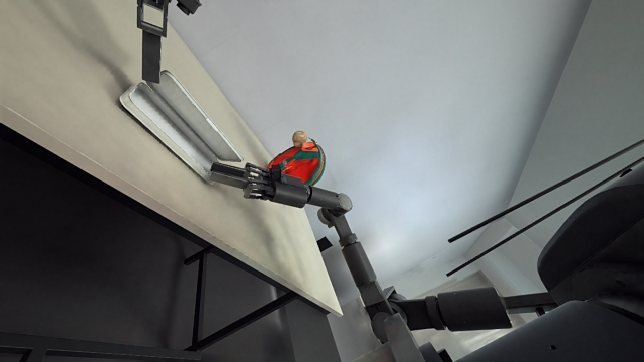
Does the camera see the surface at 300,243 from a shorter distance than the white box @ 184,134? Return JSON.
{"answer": false}

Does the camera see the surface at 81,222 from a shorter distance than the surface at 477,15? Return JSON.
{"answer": true}

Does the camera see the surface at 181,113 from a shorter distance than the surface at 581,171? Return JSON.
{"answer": false}

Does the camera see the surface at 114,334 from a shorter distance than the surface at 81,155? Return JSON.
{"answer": false}

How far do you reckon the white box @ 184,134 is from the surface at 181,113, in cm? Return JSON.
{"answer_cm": 4.2}

